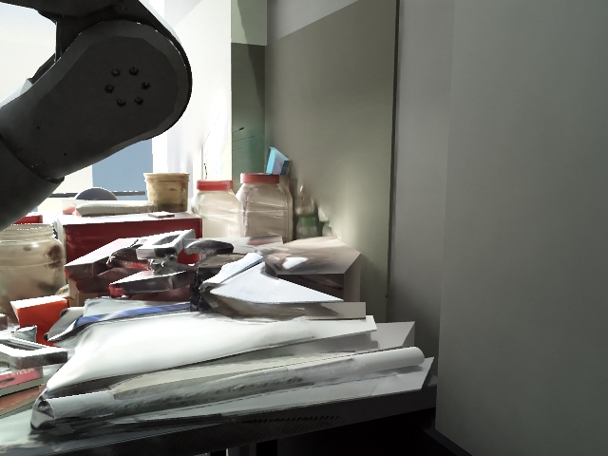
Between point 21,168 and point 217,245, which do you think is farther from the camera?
point 217,245

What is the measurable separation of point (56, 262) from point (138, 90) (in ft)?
2.695

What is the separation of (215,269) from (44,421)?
0.403 m

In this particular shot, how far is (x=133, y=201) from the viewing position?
4.867 ft

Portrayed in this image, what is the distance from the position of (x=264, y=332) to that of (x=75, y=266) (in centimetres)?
45.4

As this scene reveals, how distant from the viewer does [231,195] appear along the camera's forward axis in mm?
1507

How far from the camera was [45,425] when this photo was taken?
2.342ft

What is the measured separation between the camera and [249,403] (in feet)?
2.537

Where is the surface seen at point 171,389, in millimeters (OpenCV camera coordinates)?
(-183, 223, 750)

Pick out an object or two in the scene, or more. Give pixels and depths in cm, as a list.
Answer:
- cream tub (169, 187): 146.5 cm
- stacked grey sheets (328, 362): 84.5 cm
- white pointed sheet (235, 297): 91.1 cm
- blue box (278, 159): 156.5 cm

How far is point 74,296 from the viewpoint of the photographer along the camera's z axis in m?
1.101

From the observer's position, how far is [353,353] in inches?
34.45

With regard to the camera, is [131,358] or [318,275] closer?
[131,358]

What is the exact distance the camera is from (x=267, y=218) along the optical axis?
150.6cm

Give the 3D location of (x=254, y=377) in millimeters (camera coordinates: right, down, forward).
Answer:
(-73, 220, 795)

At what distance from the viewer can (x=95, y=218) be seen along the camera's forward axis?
1337 millimetres

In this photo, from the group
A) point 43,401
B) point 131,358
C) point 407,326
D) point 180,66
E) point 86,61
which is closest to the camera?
point 86,61

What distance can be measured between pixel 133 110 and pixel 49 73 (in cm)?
7.2
